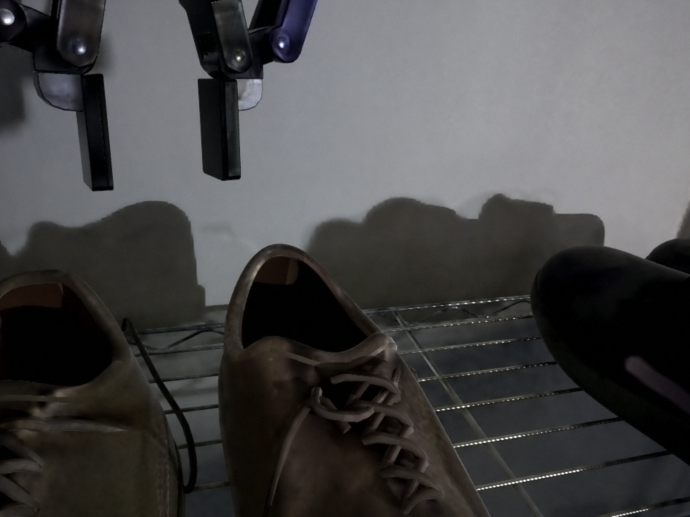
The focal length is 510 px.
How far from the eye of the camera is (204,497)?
1.745 feet

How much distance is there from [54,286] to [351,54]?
254 millimetres

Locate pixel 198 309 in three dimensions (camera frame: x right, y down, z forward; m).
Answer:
(-0.126, 0.044, 0.427)

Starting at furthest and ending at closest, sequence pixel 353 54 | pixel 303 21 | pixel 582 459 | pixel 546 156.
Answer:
pixel 582 459
pixel 546 156
pixel 353 54
pixel 303 21

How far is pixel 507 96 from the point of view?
1.409ft

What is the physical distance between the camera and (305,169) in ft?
1.316

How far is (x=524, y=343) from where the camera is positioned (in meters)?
0.579

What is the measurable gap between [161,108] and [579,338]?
13.14 inches

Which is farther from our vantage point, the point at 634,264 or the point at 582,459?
the point at 582,459

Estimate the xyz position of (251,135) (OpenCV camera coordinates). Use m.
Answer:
(-0.070, -0.092, 0.375)

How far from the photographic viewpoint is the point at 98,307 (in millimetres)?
252

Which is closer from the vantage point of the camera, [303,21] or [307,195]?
[303,21]

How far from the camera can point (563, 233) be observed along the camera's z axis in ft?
1.708

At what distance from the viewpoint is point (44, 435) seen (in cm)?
17.7

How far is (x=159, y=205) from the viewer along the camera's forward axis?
376mm

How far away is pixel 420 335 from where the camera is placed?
0.523 m

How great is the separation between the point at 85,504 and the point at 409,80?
1.135ft

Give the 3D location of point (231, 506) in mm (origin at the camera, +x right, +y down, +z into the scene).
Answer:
(-126, 273, 551)

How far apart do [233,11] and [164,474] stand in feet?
0.609

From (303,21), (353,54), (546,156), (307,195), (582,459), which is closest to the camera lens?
(303,21)

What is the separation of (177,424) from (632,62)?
1.722 ft

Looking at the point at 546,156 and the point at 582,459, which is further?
the point at 582,459

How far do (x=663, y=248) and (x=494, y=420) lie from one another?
0.281 metres
